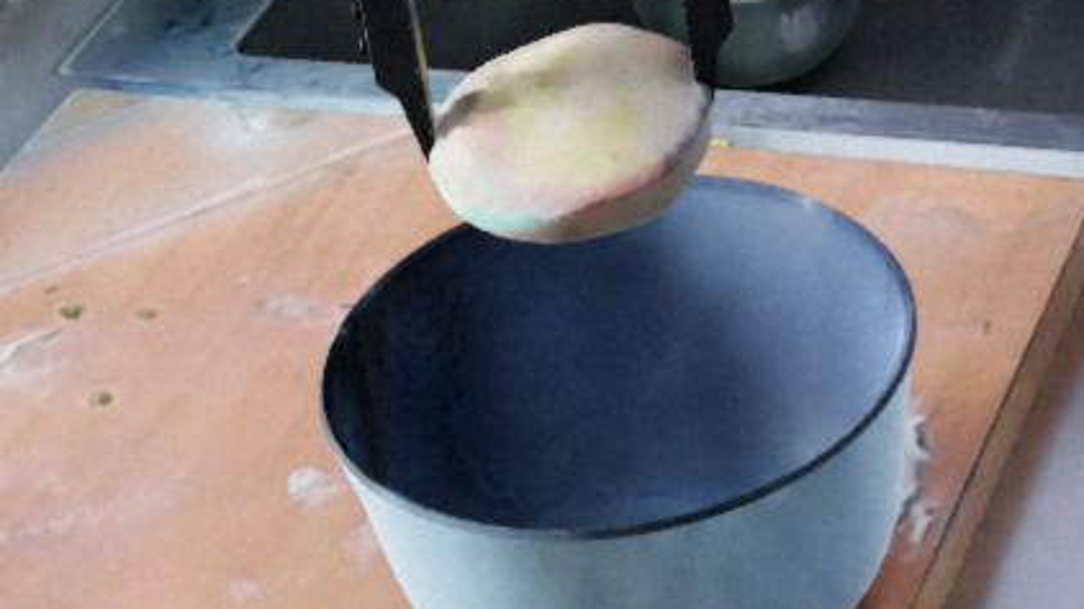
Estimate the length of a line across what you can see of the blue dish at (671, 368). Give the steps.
True size ≈ 15.0 cm
Edge pixels: (364, 506), (908, 397)
Size in pixels = √((908 - 364)² + (506 - 397)²) = 555 px
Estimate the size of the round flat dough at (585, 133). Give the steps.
True size ≈ 8.1 cm
Edge pixels: (437, 183), (711, 91)
Size in pixels = √((711 - 437)² + (183 - 91)²) = 289 px
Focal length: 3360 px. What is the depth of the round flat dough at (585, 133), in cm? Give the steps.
Distance from the camera = focal length · true size / size in pixels = 3360 · 8.1 / 289 = 94.2 cm
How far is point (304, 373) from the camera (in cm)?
110.6
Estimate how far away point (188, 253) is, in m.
1.174
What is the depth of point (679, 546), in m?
0.884
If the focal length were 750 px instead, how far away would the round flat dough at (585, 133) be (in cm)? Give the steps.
Distance from the camera = focal length · true size / size in pixels = 750 · 8.1 / 289 = 21.0 cm
